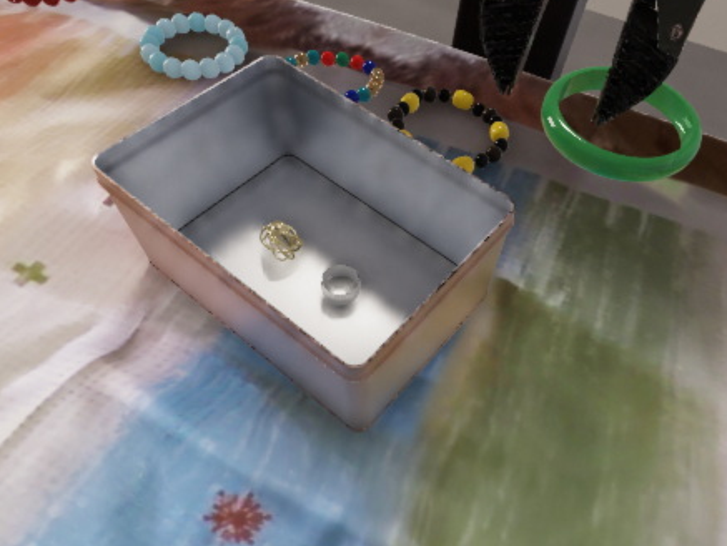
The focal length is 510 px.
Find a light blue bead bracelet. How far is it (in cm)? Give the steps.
Pixel: (172, 65)
Endpoints: (139, 46), (247, 46)
Span in pixels = 247 - 139 = 108 px
Physical span: about 6.8 cm
Distance from the camera = focal length * physical span / span in pixels = 510 * 6.8 / 108 = 32.1 cm
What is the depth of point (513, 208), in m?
0.213
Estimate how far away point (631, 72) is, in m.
0.224
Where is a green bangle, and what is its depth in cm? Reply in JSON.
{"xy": [601, 165], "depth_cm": 23.2}
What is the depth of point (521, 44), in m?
0.228
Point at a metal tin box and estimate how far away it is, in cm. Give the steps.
Pixel: (453, 222)
Endpoints: (178, 105), (454, 333)
Span in pixels = sqrt((454 - 178)^2 + (333 - 105)^2) = 358 px
Physical span: about 16.3 cm
Distance from the camera = focal length * physical span / span in pixels = 510 * 16.3 / 358 = 23.2 cm
